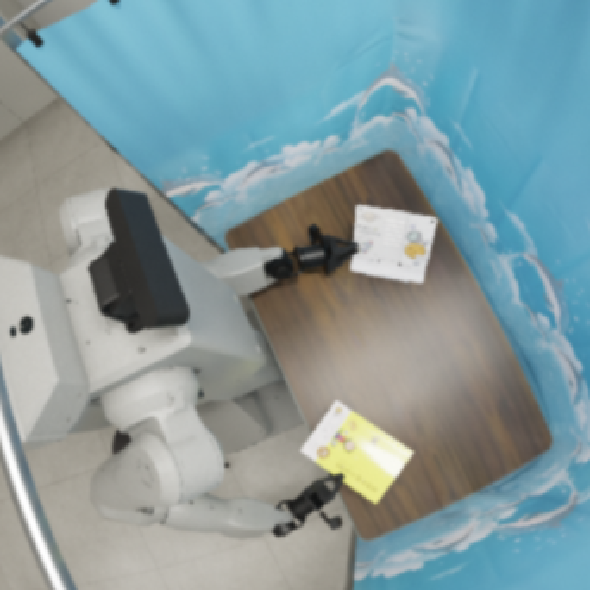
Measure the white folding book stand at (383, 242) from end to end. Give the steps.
True size ≈ 21.0 cm
Opposite edges: (353, 237), (429, 251)
Size in pixels = √((429 - 353)² + (251 - 237)²) = 77 px
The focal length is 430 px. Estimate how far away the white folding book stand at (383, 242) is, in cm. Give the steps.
Depth = focal length × true size / size in pixels = 430 × 21.0 / 77 = 117.3 cm
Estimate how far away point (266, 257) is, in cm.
109.6
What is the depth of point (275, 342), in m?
1.205
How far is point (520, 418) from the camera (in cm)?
100.4
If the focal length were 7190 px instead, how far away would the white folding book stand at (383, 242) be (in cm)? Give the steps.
Depth = focal length × true size / size in pixels = 7190 × 21.0 / 77 = 1960.9 cm
